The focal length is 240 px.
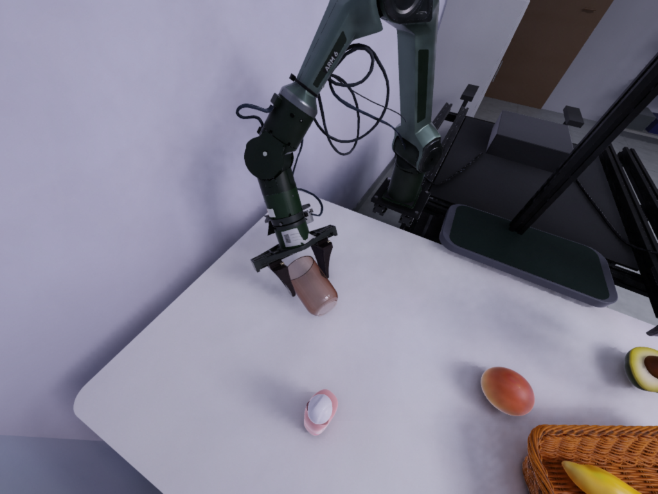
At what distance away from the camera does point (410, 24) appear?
0.311m

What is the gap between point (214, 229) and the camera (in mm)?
608

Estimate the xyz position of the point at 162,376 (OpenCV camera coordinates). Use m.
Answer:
(-0.258, 0.201, 0.380)

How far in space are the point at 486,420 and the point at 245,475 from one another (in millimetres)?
350

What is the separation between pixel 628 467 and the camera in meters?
0.328

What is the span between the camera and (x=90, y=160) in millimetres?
342

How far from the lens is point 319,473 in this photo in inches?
12.57

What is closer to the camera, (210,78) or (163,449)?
(163,449)

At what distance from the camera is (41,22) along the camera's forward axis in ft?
0.850

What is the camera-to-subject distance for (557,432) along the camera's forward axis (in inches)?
12.05

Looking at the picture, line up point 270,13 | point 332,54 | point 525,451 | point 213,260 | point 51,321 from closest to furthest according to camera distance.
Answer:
point 332,54 < point 525,451 < point 51,321 < point 270,13 < point 213,260

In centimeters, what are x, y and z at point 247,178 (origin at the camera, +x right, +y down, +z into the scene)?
(-21.3, -17.8, 63.5)

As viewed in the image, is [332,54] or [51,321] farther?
[51,321]

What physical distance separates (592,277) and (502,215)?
22.4 cm

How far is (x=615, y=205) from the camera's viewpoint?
2.352ft

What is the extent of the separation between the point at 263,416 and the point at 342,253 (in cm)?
33.5

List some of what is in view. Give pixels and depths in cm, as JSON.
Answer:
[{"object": "pink bottle", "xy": [314, 421], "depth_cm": 26.5}, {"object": "red peach", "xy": [509, 385], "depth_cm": 34.9}, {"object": "clear brown cup", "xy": [310, 285], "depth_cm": 42.8}]

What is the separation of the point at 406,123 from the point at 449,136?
0.553 meters
